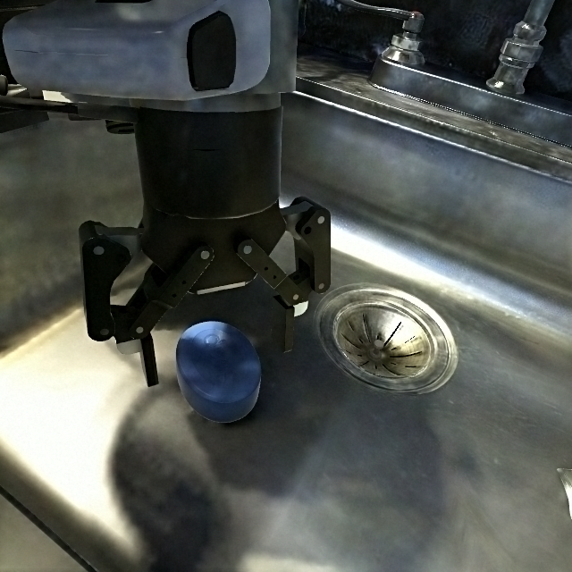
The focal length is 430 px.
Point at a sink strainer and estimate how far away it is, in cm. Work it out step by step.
Pixel: (408, 351)
Edge pixels: (337, 318), (427, 363)
Span in pixels = √((427 − 337)² + (363 − 318)²) = 101 px
Physical span ≈ 8.8 cm
Depth = focal length × physical span / span in pixels = 430 × 8.8 / 101 = 37.5 cm
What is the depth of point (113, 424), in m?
0.280
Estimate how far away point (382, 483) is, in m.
0.276
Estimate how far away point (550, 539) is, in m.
0.263
